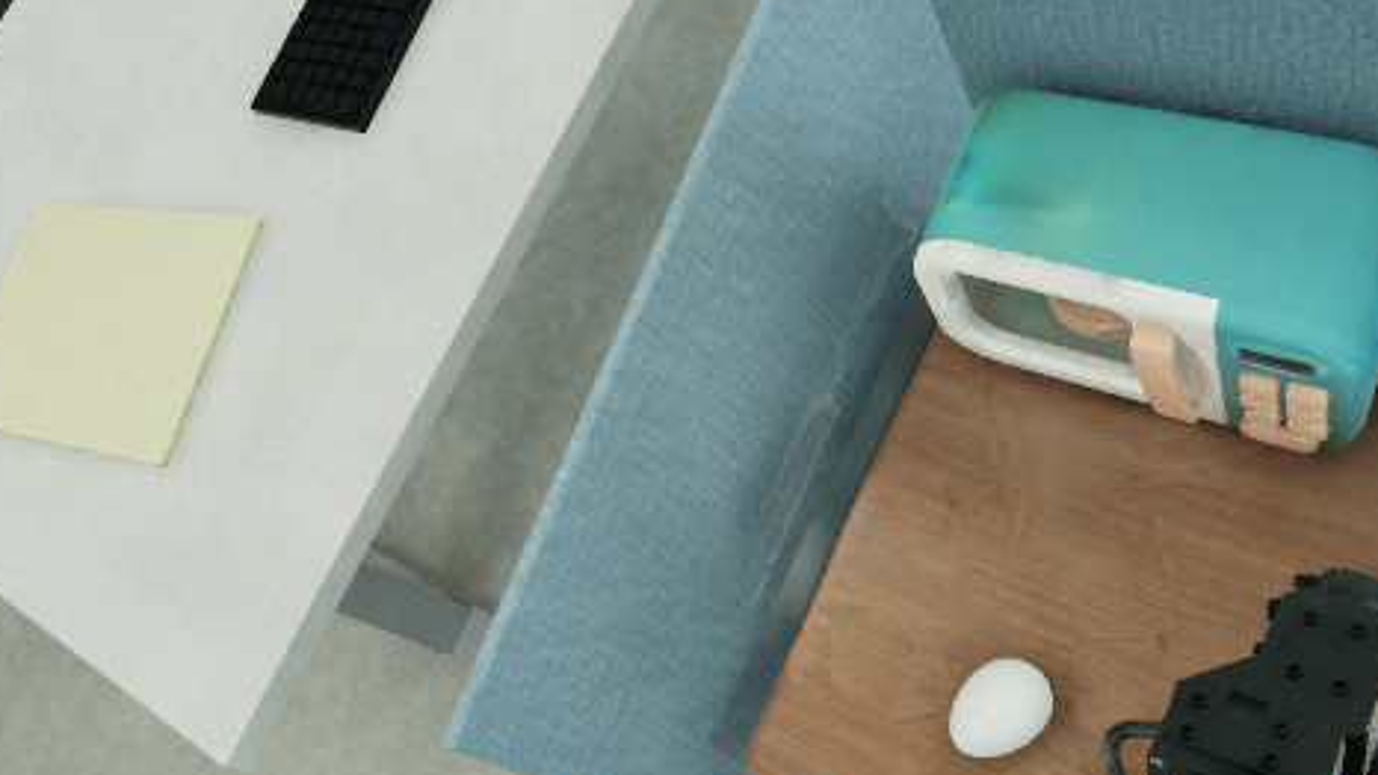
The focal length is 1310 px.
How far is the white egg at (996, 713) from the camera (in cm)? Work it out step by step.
True size ≈ 5.8 cm
Edges: (961, 749), (1039, 671)
Size in the image = sqrt((1039 - 961)^2 + (749 - 671)^2) = 110 px
Depth = focal length * true size / size in the image = 1310 * 5.8 / 110 = 69.1 cm
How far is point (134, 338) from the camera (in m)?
1.06
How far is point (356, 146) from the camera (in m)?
1.05
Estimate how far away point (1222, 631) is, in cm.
67.8
